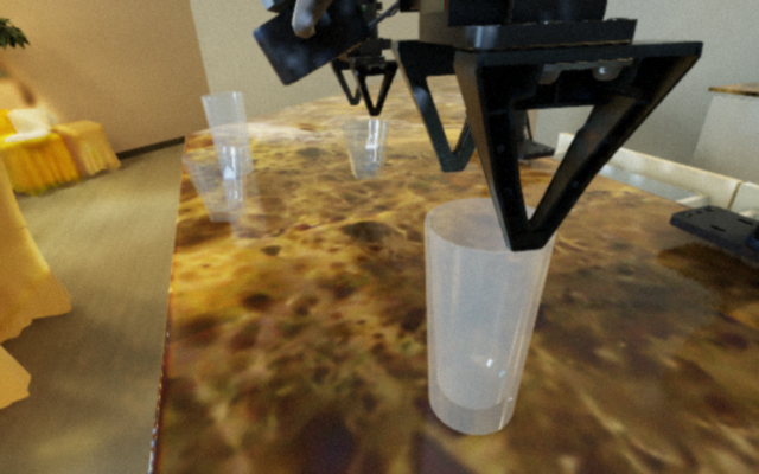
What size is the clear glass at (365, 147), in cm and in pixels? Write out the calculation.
Real span ≈ 10.8 cm
Opposite edges: (365, 118), (365, 179)
Span in pixels = 179 − 118 = 61 px
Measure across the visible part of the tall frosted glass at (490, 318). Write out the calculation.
Real span ≈ 5.9 cm
Opposite edges: (427, 303), (533, 329)
Span in pixels = √((533 − 427)² + (329 − 303)²) = 109 px
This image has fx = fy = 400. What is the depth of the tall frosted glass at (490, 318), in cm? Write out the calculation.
Depth = focal length × real span / span in pixels = 400 × 5.9 / 109 = 21.7 cm
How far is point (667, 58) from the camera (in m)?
0.124
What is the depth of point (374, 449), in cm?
24.5
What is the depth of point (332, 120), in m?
1.117
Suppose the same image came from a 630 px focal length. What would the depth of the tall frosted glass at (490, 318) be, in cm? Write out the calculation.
Depth = focal length × real span / span in pixels = 630 × 5.9 / 109 = 34.1 cm
